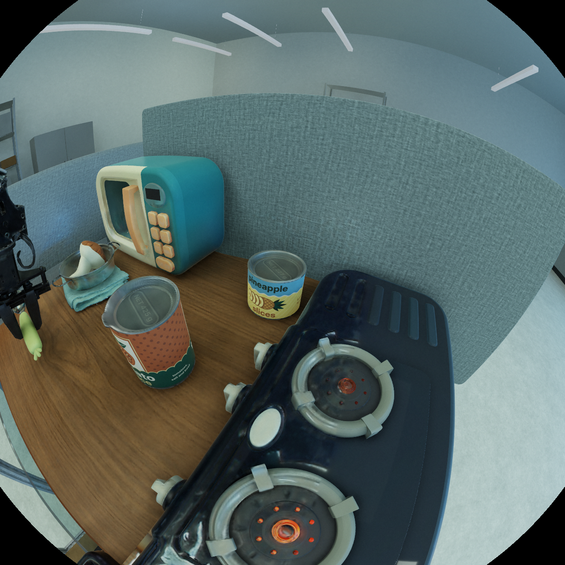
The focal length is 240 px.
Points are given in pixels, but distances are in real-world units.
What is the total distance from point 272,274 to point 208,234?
12.7 centimetres

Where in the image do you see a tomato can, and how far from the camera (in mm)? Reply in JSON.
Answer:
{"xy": [167, 362], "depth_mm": 173}

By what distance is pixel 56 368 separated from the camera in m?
0.173

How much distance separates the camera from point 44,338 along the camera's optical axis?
7.75 inches

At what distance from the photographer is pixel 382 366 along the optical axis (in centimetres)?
17.1

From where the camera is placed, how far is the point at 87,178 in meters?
0.428

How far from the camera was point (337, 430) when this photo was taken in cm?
13.0

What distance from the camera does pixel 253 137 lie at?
0.280 metres

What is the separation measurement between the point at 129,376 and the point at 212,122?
0.345m

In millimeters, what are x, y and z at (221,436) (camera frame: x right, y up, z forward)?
(-40, -100, 131)

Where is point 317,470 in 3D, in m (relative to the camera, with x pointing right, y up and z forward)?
(0.021, -0.114, 0.113)

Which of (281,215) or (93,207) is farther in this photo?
(93,207)

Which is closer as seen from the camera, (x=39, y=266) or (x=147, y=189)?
(x=147, y=189)

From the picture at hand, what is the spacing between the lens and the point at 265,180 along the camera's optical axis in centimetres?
30.8

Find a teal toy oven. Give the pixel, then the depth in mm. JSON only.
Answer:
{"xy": [147, 190], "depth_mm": 254}

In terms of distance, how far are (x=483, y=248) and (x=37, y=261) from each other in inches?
28.62

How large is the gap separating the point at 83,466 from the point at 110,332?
0.159 m

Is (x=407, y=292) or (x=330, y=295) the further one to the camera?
(x=407, y=292)

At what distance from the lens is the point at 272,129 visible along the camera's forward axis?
26.4cm

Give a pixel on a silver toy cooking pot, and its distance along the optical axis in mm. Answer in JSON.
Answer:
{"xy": [92, 276], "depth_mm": 264}
